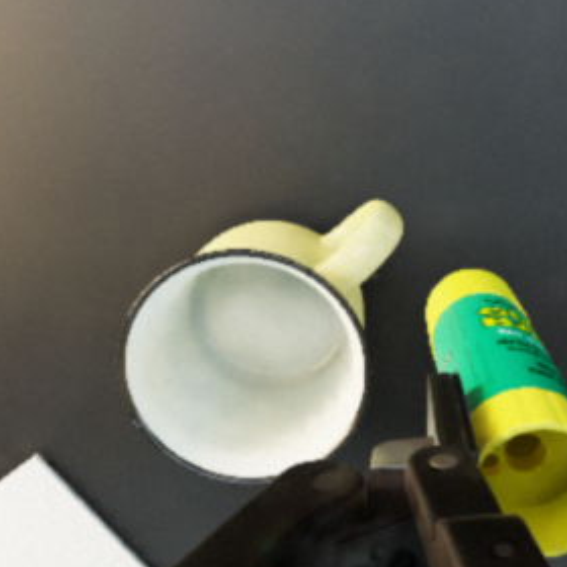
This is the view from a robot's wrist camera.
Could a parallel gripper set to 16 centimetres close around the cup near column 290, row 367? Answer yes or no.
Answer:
Yes.
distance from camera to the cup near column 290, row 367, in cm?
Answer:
It's 37.3 centimetres away.
